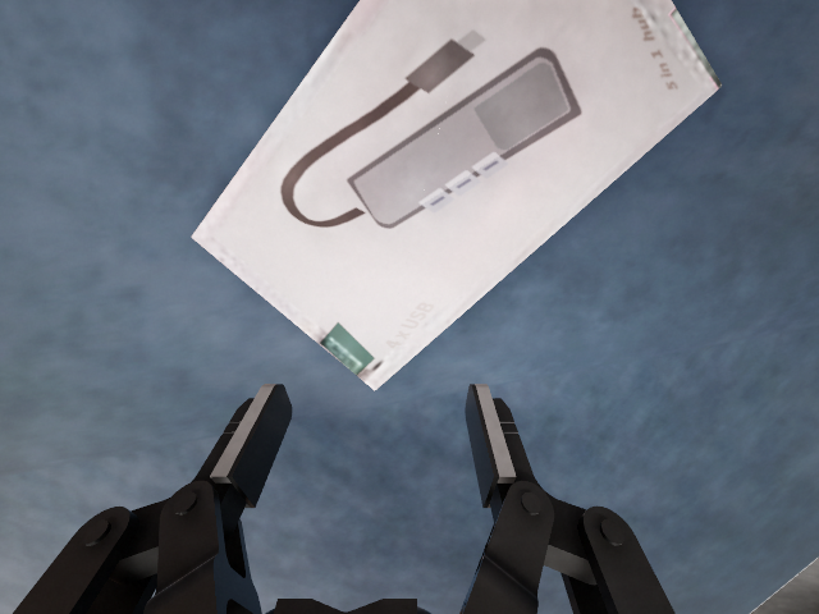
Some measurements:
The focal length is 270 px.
In the left-right direction, point column 477, row 270 is displaced from the claw by 4.4 centimetres right.
Compared with the jaws, point column 406, row 76 is off to the right.
The horizontal offset in the image from the tool tip to point column 425, row 312 is 2.1 centimetres right.
